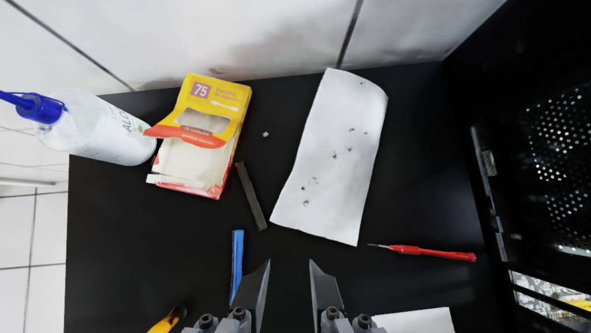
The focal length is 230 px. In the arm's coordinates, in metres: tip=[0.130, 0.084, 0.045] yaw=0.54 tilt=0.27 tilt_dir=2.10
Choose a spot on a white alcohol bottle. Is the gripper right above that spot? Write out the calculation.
White alcohol bottle: pixel (83, 125)
Where the gripper would land: (291, 238)
Gap right in the picture: about -0.180 m
Gap up in the picture: about 0.110 m
Picture right, in the arm's axes = (cos(yaw), sin(yaw)) = (cos(0.54), sin(0.54)) = (0.858, 0.514)
Picture up, in the arm's axes = (-sin(yaw), cos(yaw)) = (-0.514, 0.858)
Move = gap right * picture right + gap up * picture up = -0.180 * (0.858, 0.514) + 0.110 * (-0.514, 0.858) = (-0.211, 0.002) m
Target = tip + move = (0.130, 0.084) + (-0.211, 0.002) = (-0.081, 0.086) m
Length of the move = sqrt((-0.211)^2 + 0.002^2) = 0.211 m
Lined up (within 0.02 m)? 0.211 >= 0.02, so no
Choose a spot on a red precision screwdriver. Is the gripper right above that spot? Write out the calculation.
Red precision screwdriver: pixel (406, 248)
Where the gripper would land: (291, 238)
Gap right in the picture: about 0.132 m
Gap up in the picture: about -0.011 m
Picture right, in the arm's axes = (cos(yaw), sin(yaw)) = (cos(0.54), sin(0.54)) = (0.858, 0.514)
Picture up, in the arm's axes = (-sin(yaw), cos(yaw)) = (-0.514, 0.858)
Move = gap right * picture right + gap up * picture up = 0.132 * (0.858, 0.514) + (-0.011) * (-0.514, 0.858) = (0.119, 0.058) m
Target = tip + move = (0.130, 0.084) + (0.119, 0.058) = (0.249, 0.142) m
Length of the move = sqrt(0.119^2 + 0.058^2) = 0.132 m
Lined up (within 0.02 m)? 0.132 >= 0.02, so no
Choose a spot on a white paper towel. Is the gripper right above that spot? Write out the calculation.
White paper towel: pixel (347, 156)
Where the gripper would land: (291, 238)
Gap right in the picture: about 0.065 m
Gap up in the picture: about 0.096 m
Picture right, in the arm's axes = (cos(yaw), sin(yaw)) = (cos(0.54), sin(0.54)) = (0.858, 0.514)
Picture up, in the arm's axes = (-sin(yaw), cos(yaw)) = (-0.514, 0.858)
Move = gap right * picture right + gap up * picture up = 0.065 * (0.858, 0.514) + 0.096 * (-0.514, 0.858) = (0.006, 0.116) m
Target = tip + move = (0.130, 0.084) + (0.006, 0.116) = (0.136, 0.200) m
Length of the move = sqrt(0.006^2 + 0.116^2) = 0.116 m
Lined up (within 0.02 m)? 0.116 >= 0.02, so no
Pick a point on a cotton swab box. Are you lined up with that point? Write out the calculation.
Cotton swab box: pixel (214, 103)
Where the gripper would land: (291, 238)
Gap right in the picture: about -0.095 m
Gap up in the picture: about 0.166 m
Picture right, in the arm's axes = (cos(yaw), sin(yaw)) = (cos(0.54), sin(0.54)) = (0.858, 0.514)
Picture up, in the arm's axes = (-sin(yaw), cos(yaw)) = (-0.514, 0.858)
Move = gap right * picture right + gap up * picture up = -0.095 * (0.858, 0.514) + 0.166 * (-0.514, 0.858) = (-0.167, 0.094) m
Target = tip + move = (0.130, 0.084) + (-0.167, 0.094) = (-0.037, 0.178) m
Length of the move = sqrt((-0.167)^2 + 0.094^2) = 0.192 m
Lined up (within 0.02 m)? 0.192 >= 0.02, so no
